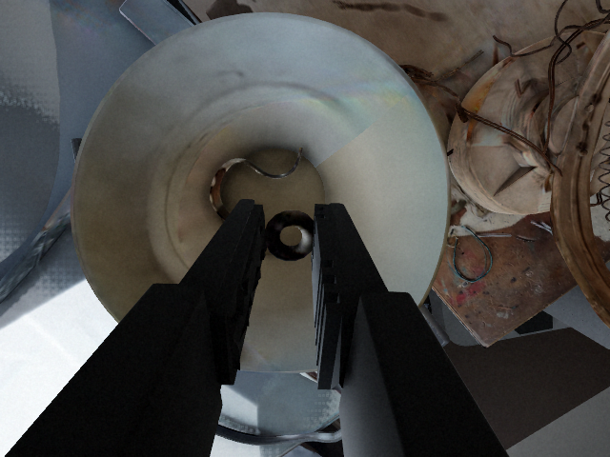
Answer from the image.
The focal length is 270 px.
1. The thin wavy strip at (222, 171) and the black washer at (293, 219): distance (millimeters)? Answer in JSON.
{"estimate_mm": 117}
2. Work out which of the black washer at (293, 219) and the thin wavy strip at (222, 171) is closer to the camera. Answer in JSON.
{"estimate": "black washer"}
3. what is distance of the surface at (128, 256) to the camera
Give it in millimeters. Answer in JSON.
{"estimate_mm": 125}
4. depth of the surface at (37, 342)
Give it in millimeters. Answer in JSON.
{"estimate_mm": 217}
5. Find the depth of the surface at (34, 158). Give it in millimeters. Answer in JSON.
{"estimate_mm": 184}
